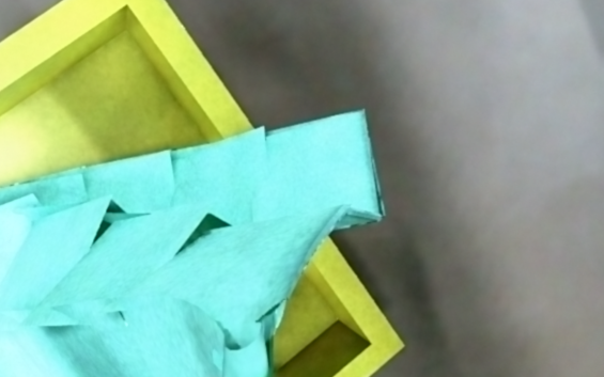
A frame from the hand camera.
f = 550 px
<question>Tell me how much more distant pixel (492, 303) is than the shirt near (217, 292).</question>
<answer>About 38.2 centimeters</answer>
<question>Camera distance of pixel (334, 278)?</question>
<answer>About 42.7 centimeters</answer>
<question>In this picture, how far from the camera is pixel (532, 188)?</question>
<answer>About 57.9 centimeters</answer>
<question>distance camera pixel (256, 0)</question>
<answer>About 48.0 centimeters</answer>
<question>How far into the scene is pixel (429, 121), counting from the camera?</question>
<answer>About 53.6 centimeters</answer>
